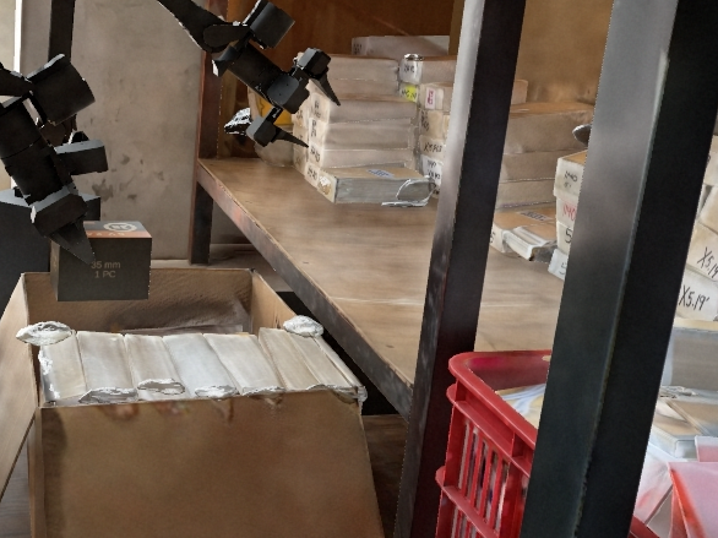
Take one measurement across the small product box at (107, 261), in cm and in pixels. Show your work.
Real size ~ 12.7 cm
Edges: (50, 261), (150, 261)
Size in pixels = 150 - 50 = 100 px
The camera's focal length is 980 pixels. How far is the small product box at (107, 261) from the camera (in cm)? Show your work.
Distance from the camera = focal length * real size / size in pixels = 980 * 12.7 / 100 = 124.5 cm
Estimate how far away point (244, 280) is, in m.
1.387
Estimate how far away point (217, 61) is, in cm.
160.1
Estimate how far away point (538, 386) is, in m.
0.874
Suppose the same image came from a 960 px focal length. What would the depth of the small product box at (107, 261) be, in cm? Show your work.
Distance from the camera = focal length * real size / size in pixels = 960 * 12.7 / 100 = 121.9 cm
